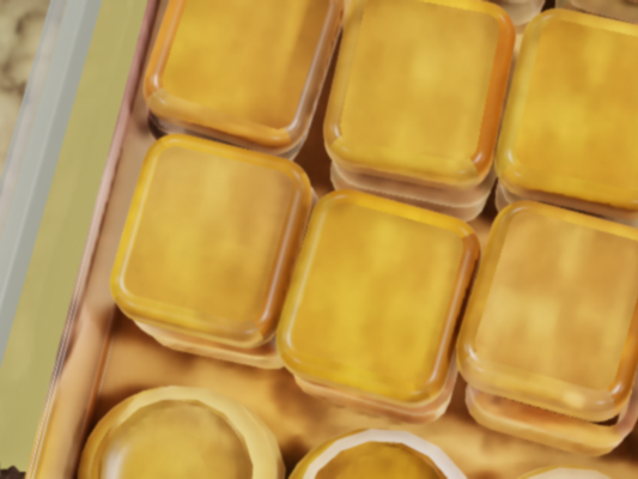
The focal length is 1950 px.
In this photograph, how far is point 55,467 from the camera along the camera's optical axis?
0.569 metres

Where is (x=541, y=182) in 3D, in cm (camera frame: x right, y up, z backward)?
(6.2, 1.6, -54.6)

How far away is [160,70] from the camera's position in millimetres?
553

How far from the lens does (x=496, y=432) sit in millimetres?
590

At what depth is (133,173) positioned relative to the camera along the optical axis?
0.592 meters

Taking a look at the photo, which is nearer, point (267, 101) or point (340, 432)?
point (267, 101)

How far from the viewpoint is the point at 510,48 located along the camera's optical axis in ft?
1.821

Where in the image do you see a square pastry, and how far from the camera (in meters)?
[582,80], 0.550 meters

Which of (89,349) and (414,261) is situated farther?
(89,349)

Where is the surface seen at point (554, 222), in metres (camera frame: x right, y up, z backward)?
(0.065, 0.005, -0.539)

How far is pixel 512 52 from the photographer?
1.828 feet

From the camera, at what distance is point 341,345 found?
1.760 feet

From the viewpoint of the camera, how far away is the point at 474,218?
604 millimetres

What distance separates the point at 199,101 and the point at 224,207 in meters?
0.032

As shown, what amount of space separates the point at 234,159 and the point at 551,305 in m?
0.098

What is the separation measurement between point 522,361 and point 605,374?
2.2 centimetres

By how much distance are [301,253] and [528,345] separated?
0.225ft
